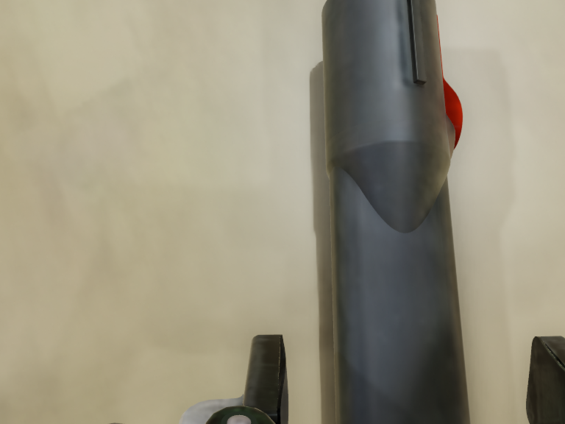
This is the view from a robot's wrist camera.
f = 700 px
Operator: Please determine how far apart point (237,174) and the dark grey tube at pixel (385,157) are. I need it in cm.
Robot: roughly 5.2 cm
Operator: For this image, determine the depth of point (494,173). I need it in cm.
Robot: roughly 21.4 cm
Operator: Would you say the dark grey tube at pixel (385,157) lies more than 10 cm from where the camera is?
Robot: yes
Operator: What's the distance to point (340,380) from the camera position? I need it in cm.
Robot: roughly 17.0 cm
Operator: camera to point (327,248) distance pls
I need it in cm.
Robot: roughly 20.5 cm
